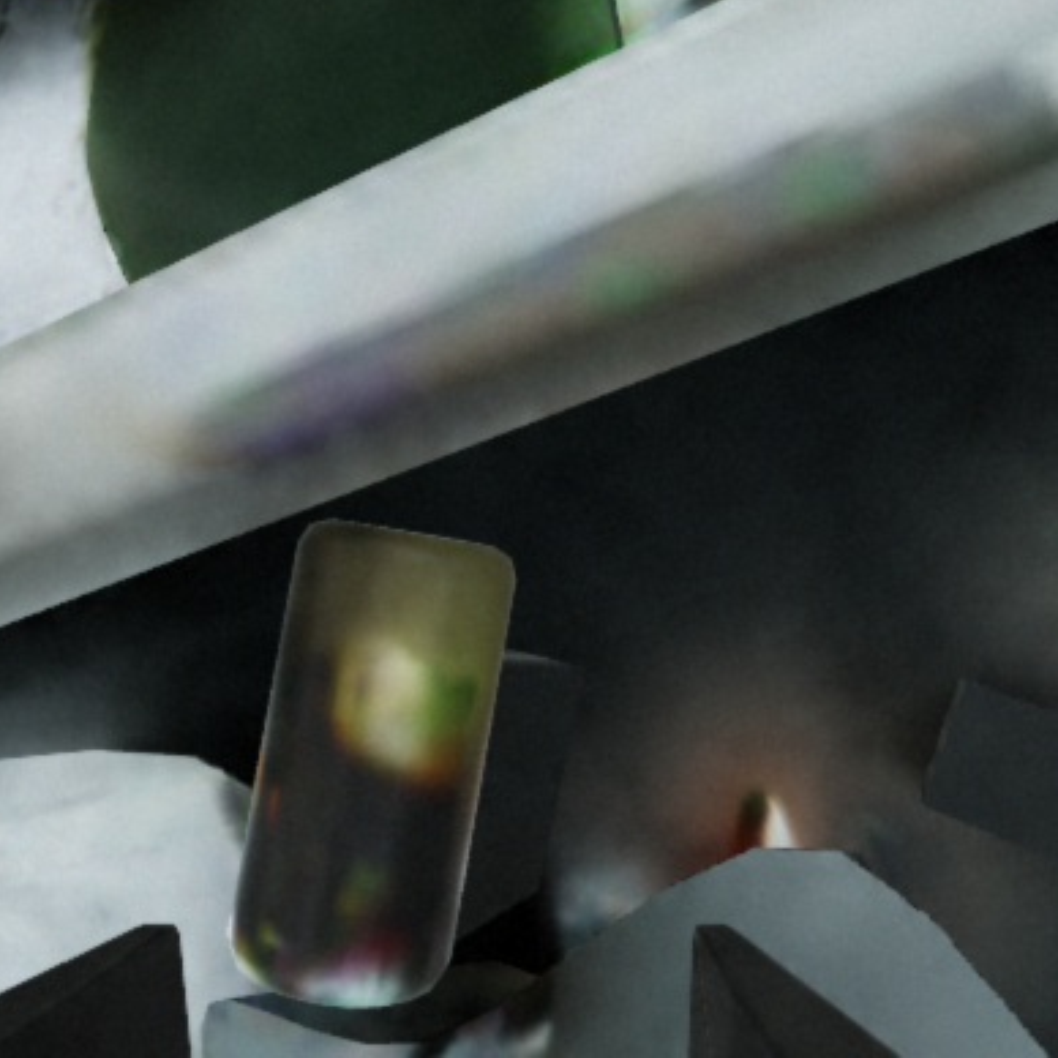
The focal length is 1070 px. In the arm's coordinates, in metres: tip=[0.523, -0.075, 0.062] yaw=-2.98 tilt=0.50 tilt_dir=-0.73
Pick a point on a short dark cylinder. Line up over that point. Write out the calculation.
Short dark cylinder: pixel (328, 816)
Where the gripper would land: (659, 837)
Gap right in the image ≈ -0.016 m
Gap up in the image ≈ 0.012 m
Image right, in the arm's axes = (cos(yaw), sin(yaw)) = (cos(-2.98), sin(-2.98)) = (-0.987, -0.161)
Image up, in the arm's axes = (-sin(yaw), cos(yaw)) = (0.161, -0.987)
Move = gap right * image right + gap up * image up = -0.016 * (-0.987, -0.161) + 0.012 * (0.161, -0.987) = (0.018, -0.009) m
Goal = tip + move = (0.523, -0.075) + (0.018, -0.009) = (0.541, -0.084) m
Distance to move = sqrt(0.018^2 + (-0.009)^2) = 0.02012 m
Lined up already (within 0.02 m)? 0.02012 >= 0.02, so no
